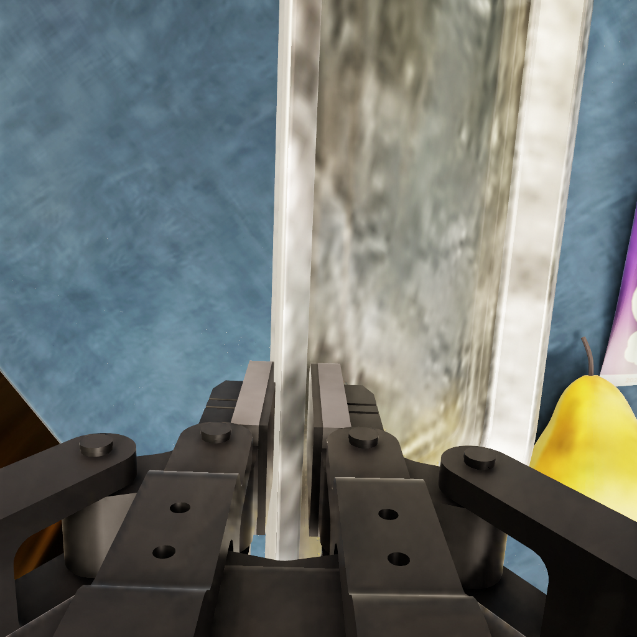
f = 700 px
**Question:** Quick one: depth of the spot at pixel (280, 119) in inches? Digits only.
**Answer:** 5.9

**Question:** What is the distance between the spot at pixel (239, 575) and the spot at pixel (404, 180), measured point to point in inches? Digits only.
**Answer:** 5.6

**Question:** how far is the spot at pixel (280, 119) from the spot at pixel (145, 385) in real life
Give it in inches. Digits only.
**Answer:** 10.8

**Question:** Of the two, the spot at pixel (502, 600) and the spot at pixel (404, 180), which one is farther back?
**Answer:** spot at pixel (404, 180)

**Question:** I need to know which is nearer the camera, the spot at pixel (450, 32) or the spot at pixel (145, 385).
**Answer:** spot at pixel (450, 32)

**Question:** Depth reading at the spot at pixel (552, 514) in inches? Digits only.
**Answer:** 3.8

